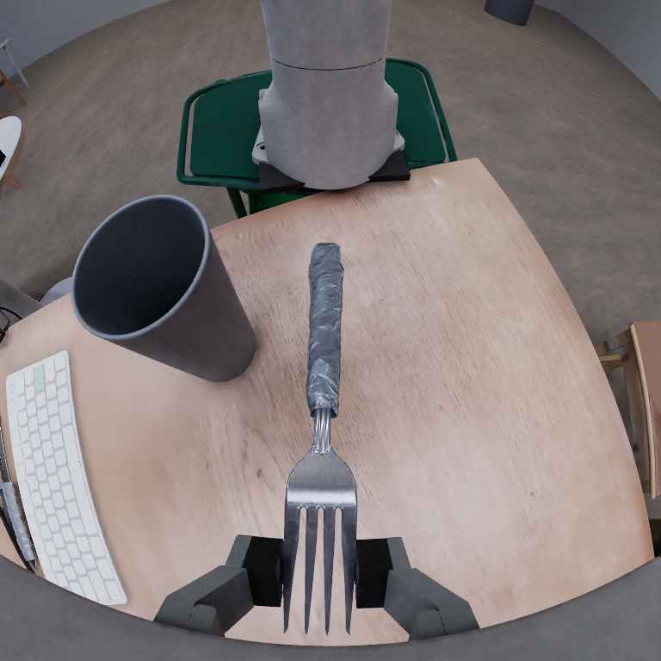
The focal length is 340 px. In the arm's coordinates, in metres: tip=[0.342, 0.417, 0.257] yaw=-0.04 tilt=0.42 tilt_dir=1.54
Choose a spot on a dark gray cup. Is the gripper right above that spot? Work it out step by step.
Dark gray cup: pixel (130, 262)
Going straight down, the gripper lands at: (327, 486)
Gap right in the picture ~ -0.129 m
Gap up in the picture ~ 0.143 m
Picture right, in the arm's axes = (cos(yaw), sin(yaw)) = (cos(-0.04), sin(-0.04)) = (0.999, -0.040)
Picture up, in the arm's axes = (-sin(yaw), cos(yaw)) = (0.040, 0.999)
Move = gap right * picture right + gap up * picture up = -0.129 * (0.999, -0.040) + 0.143 * (0.040, 0.999) = (-0.123, 0.148) m
New position = tip + move = (0.342, 0.417) + (-0.123, 0.148) = (0.219, 0.565) m
Length of the move = sqrt((-0.123)**2 + 0.148**2) = 0.192 m
Lined up (within 0.02 m)? 0.192 >= 0.02, so no
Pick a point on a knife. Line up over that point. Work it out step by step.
Knife: pixel (14, 499)
Going straight down, the gripper lands at: (327, 486)
Gap right in the picture ~ -0.362 m
Gap up in the picture ~ -0.070 m
Picture right, in the arm's axes = (cos(yaw), sin(yaw)) = (cos(-0.04), sin(-0.04)) = (0.999, -0.040)
Picture up, in the arm's axes = (-sin(yaw), cos(yaw)) = (0.040, 0.999)
Move = gap right * picture right + gap up * picture up = -0.362 * (0.999, -0.040) + (-0.070) * (0.040, 0.999) = (-0.364, -0.055) m
New position = tip + move = (0.342, 0.417) + (-0.364, -0.055) = (-0.022, 0.362) m
Length of the move = sqrt((-0.364)**2 + (-0.055)**2) = 0.368 m
Lined up before moving (within 0.02 m)? 0.368 >= 0.02, so no
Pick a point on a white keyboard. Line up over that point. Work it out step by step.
White keyboard: pixel (46, 486)
Going straight down, the gripper lands at: (327, 486)
Gap right in the picture ~ -0.299 m
Gap up in the picture ~ -0.039 m
Picture right, in the arm's axes = (cos(yaw), sin(yaw)) = (cos(-0.04), sin(-0.04)) = (0.999, -0.040)
Picture up, in the arm's axes = (-sin(yaw), cos(yaw)) = (0.040, 0.999)
Move = gap right * picture right + gap up * picture up = -0.299 * (0.999, -0.040) + (-0.039) * (0.040, 0.999) = (-0.300, -0.027) m
New position = tip + move = (0.342, 0.417) + (-0.300, -0.027) = (0.042, 0.390) m
Length of the move = sqrt((-0.300)**2 + (-0.027)**2) = 0.301 m
Lined up before moving (within 0.02 m)? 0.301 >= 0.02, so no
